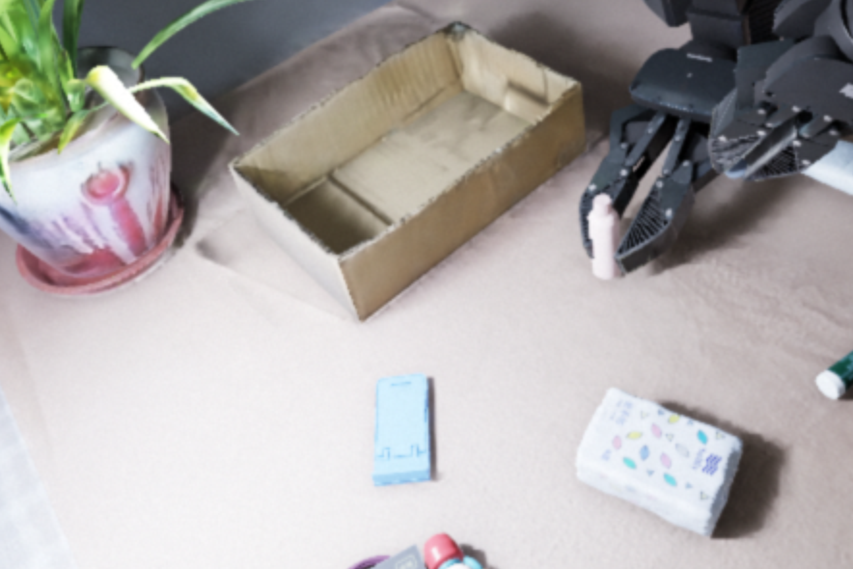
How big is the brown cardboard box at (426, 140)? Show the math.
Real size ~ 27.0 cm
Endpoints: (283, 252), (532, 59)
Size in the image = sqrt((532 - 283)**2 + (252 - 59)**2) = 315 px
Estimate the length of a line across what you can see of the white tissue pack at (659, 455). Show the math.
Real size ~ 5.8 cm
Endpoints: (638, 506), (678, 414)
Size in the image = sqrt((678 - 638)**2 + (506 - 414)**2) = 100 px
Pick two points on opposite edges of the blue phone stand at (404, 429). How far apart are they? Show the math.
Real size ~ 3.6 cm
Endpoints: (374, 429), (428, 429)
Size in the image = 428 - 374 = 54 px
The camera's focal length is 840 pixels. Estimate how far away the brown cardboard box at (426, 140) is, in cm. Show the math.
Distance = focal length * real size / size in the image = 840 * 27.0 / 315 = 72.0 cm
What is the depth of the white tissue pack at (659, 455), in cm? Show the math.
Distance = focal length * real size / size in the image = 840 * 5.8 / 100 = 48.7 cm
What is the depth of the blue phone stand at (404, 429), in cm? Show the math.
Distance = focal length * real size / size in the image = 840 * 3.6 / 54 = 56.0 cm
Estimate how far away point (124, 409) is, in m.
0.62
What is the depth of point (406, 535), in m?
0.50
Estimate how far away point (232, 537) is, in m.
0.53
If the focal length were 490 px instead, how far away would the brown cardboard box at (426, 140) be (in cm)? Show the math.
Distance = focal length * real size / size in the image = 490 * 27.0 / 315 = 42.0 cm
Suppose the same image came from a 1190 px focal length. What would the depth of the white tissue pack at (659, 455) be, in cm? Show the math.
Distance = focal length * real size / size in the image = 1190 * 5.8 / 100 = 69.0 cm
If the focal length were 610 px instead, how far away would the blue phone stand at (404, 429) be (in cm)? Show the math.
Distance = focal length * real size / size in the image = 610 * 3.6 / 54 = 40.7 cm
